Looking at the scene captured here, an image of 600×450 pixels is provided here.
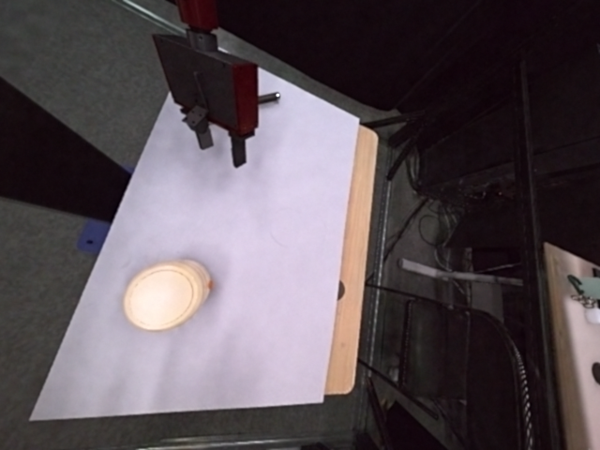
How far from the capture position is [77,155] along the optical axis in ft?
1.202

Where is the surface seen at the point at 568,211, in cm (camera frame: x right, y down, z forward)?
(155.4, -7.9, 101.0)

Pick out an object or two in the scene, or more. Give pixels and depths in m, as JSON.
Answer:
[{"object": "folding chair", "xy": [472, 374], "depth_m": 0.574}, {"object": "cream ringed container", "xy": [168, 286], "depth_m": 0.261}]

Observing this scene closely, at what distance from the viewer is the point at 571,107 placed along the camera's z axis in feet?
2.595

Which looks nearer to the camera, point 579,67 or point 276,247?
point 276,247

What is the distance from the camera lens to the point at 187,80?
0.259 metres

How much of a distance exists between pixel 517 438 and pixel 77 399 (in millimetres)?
918

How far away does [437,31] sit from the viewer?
898 mm

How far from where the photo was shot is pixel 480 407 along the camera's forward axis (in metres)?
0.526

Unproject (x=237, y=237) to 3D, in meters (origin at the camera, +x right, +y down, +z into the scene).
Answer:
(-0.142, 0.029, 0.396)

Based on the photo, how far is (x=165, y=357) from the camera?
322 millimetres

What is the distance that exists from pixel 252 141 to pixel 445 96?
130.2cm

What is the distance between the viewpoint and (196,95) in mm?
265

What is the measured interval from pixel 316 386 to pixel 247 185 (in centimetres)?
49.7

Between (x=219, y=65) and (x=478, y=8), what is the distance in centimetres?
142.7

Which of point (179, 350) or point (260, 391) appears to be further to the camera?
point (260, 391)

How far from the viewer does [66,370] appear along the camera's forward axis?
279 mm

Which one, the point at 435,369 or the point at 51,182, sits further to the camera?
the point at 435,369
